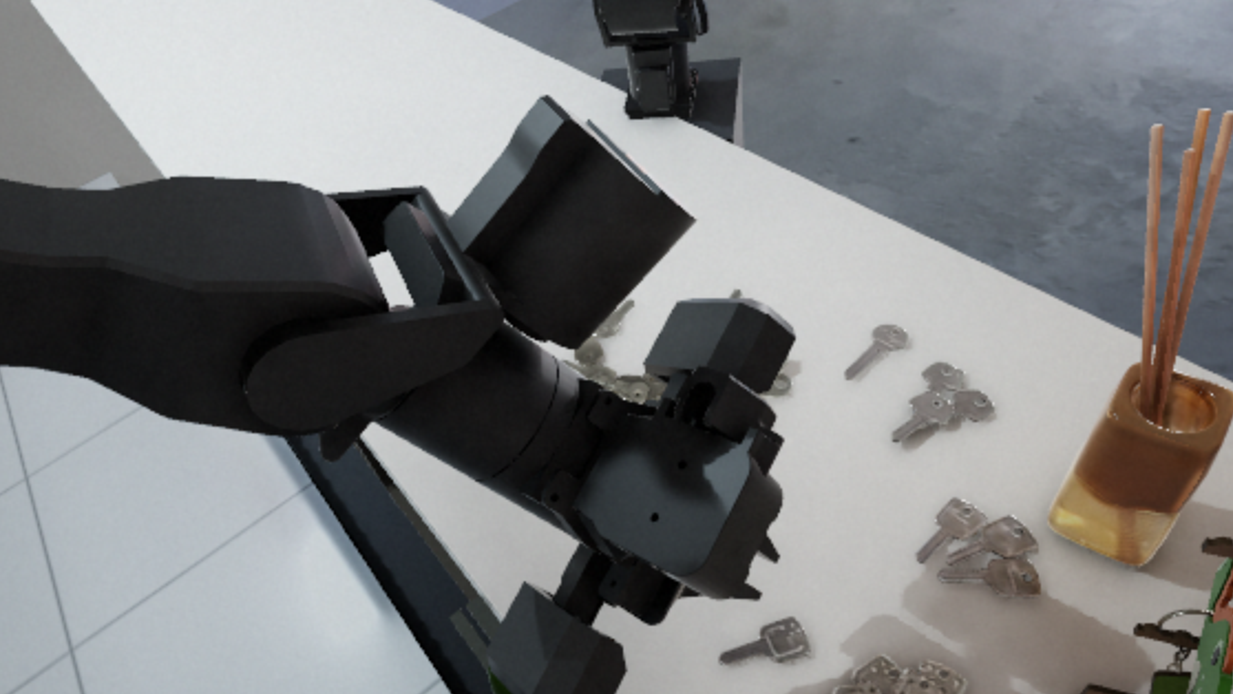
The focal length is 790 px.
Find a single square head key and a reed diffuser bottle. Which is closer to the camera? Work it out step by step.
Single square head key: pixel (781, 644), depth ~ 40.2 cm
Reed diffuser bottle: pixel (1158, 469), depth ~ 34.3 cm
Compare the depths: 34.3 < 40.2
Closer to the camera: reed diffuser bottle
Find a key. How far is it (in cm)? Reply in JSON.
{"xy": [920, 416], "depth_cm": 46.8}
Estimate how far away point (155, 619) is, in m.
1.52
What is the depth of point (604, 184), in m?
0.24
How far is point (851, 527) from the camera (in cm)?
43.9
